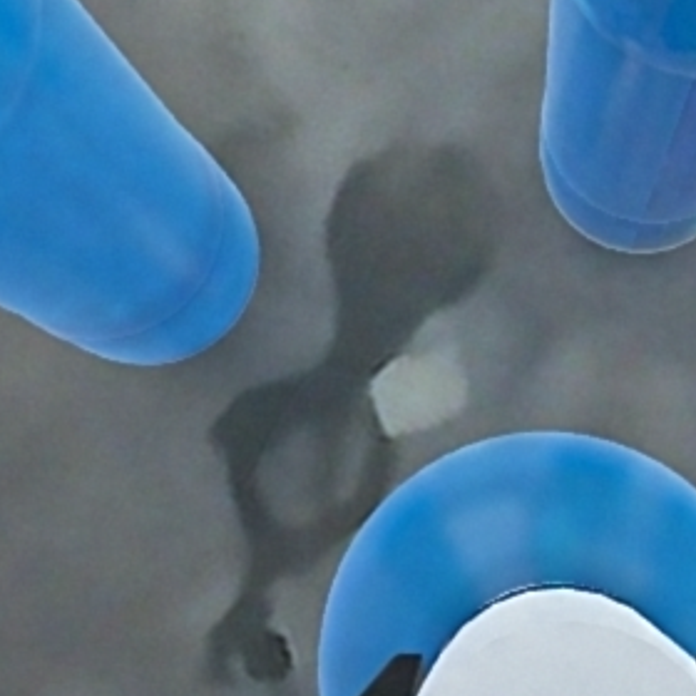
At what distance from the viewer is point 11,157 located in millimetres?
225

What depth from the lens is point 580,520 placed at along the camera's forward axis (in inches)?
5.10

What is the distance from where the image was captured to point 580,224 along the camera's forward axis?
37.2 cm

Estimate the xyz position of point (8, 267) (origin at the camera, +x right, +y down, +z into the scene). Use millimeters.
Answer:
(-77, -18, 262)

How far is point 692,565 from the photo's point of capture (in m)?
0.129

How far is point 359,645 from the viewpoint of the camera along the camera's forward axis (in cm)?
13.7

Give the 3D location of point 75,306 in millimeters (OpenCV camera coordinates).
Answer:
(-72, -10, 299)

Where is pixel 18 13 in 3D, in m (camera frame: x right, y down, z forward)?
(-0.058, -0.060, 0.210)

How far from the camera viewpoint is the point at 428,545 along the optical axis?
0.136 m

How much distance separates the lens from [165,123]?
0.294 metres

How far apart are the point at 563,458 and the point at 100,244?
0.528 ft

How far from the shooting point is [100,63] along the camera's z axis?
0.822 feet

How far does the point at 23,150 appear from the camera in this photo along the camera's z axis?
0.745 ft
